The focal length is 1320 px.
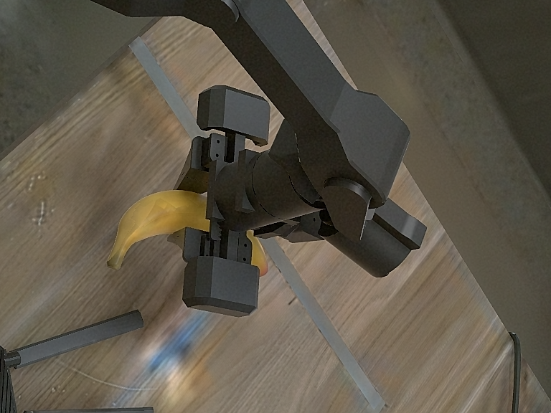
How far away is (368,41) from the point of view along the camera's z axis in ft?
9.00

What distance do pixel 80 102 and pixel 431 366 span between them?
513mm

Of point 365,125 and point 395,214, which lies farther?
point 395,214

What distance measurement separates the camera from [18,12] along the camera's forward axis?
2197 millimetres

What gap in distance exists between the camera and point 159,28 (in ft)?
4.19

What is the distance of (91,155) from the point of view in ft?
3.96

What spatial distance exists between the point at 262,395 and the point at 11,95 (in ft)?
3.38

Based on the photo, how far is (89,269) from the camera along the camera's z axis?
1.19m

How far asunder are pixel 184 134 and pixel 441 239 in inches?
14.61

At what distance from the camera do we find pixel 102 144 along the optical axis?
121.6 cm

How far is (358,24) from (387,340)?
4.614 ft

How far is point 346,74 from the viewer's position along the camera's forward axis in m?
1.44

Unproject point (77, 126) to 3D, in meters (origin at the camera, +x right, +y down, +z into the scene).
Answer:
(-0.179, -0.073, 1.201)

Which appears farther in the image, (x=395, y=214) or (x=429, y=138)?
(x=429, y=138)

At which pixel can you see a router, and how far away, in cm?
(110,325), 116.2 cm

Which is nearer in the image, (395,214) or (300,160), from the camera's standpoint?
(300,160)

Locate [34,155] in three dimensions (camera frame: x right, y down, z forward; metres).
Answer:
(-0.213, -0.045, 1.167)

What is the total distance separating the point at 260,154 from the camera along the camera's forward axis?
1.03 meters
